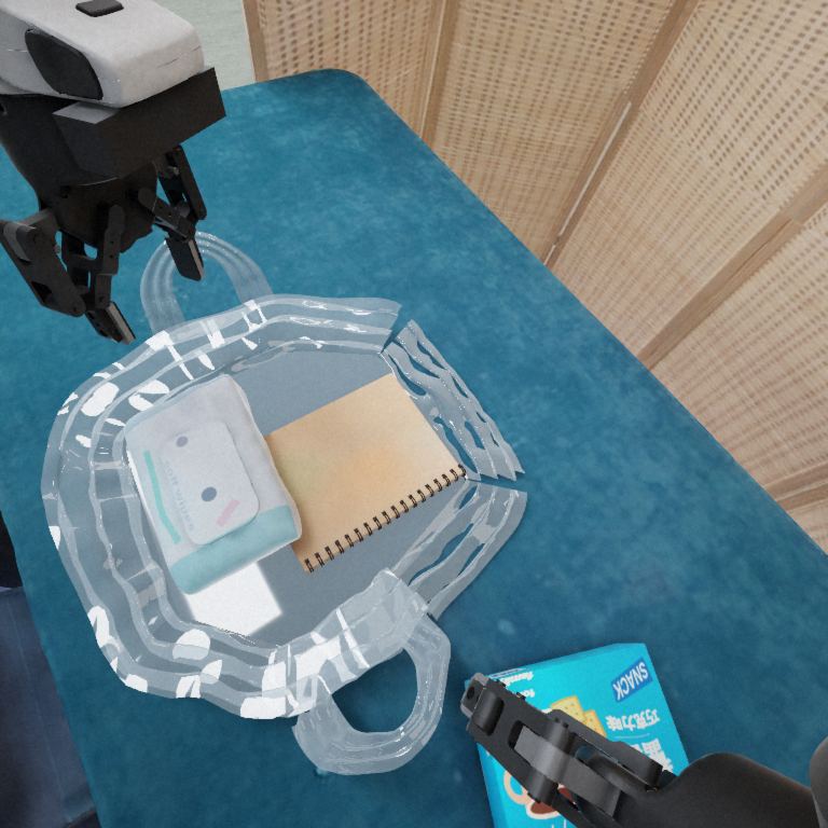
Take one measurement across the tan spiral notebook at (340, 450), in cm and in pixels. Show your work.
Actual span: about 14.6 cm
Opposite edges: (314, 410), (386, 522)
Apparent span = sqrt((386 - 314)^2 + (522 - 410)^2) = 133 px
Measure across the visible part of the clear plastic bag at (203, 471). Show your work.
Actual span: about 43.0 cm
Opposite edges: (58, 413), (472, 581)
Apparent span = sqrt((472 - 58)^2 + (581 - 413)^2) = 447 px
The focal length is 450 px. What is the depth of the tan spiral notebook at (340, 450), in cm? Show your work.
Depth = focal length * actual span / apparent span = 450 * 14.6 / 133 = 49.4 cm
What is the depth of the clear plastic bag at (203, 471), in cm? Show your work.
Depth = focal length * actual span / apparent span = 450 * 43.0 / 447 = 43.3 cm
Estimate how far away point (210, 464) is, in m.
0.400
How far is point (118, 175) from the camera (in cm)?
22.5
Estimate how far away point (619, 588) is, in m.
0.469
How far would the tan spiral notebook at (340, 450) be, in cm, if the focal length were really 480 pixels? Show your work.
Depth = focal length * actual span / apparent span = 480 * 14.6 / 133 = 52.7 cm
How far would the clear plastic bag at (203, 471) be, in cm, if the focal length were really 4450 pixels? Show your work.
Depth = focal length * actual span / apparent span = 4450 * 43.0 / 447 = 428.1 cm
